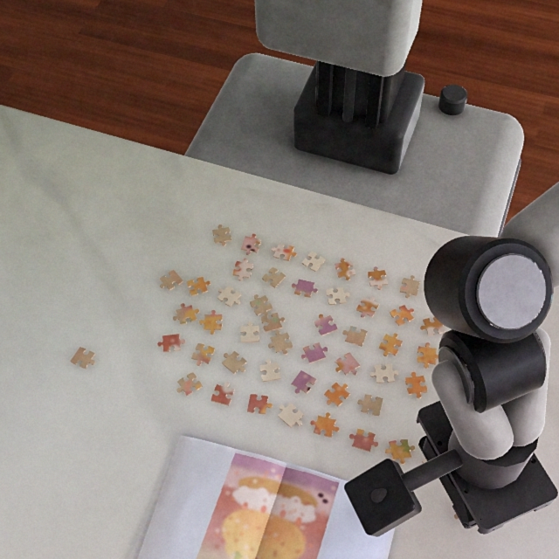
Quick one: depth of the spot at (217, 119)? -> 1.294m
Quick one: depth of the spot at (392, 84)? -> 1.126m
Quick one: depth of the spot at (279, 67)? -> 1.350m
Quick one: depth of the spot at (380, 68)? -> 0.914m
